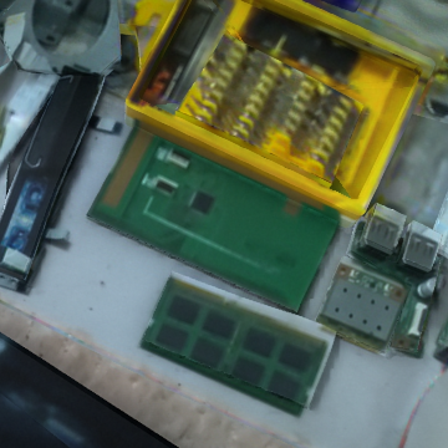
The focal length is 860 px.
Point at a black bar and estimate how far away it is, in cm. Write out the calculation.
Pixel: (61, 140)
Edges: (1, 273), (81, 75)
Size in pixels = √((81 - 1)² + (273 - 75)²) = 214 px
Real size ≈ 9.1 cm
Distance = focal length × real size / size in pixels = 860 × 9.1 / 214 = 36.6 cm
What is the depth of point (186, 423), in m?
0.33
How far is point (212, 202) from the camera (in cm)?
35.3
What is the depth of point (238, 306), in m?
0.34
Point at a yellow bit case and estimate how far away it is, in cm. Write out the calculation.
Pixel: (294, 82)
Edges: (140, 26), (395, 146)
Size in pixels = √((395 - 140)² + (146 - 26)²) = 282 px
Real size ≈ 12.0 cm
Distance = focal length × real size / size in pixels = 860 × 12.0 / 282 = 36.6 cm
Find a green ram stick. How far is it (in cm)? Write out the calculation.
Pixel: (203, 327)
Edges: (157, 302), (323, 368)
Size in pixels = √((323 - 157)² + (368 - 302)²) = 179 px
Real size ≈ 7.0 cm
Distance = focal length × real size / size in pixels = 860 × 7.0 / 179 = 33.6 cm
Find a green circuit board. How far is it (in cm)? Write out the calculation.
Pixel: (199, 212)
Edges: (110, 170), (317, 267)
Size in pixels = √((317 - 110)² + (267 - 170)²) = 229 px
Real size ≈ 9.3 cm
Distance = focal length × real size / size in pixels = 860 × 9.3 / 229 = 34.9 cm
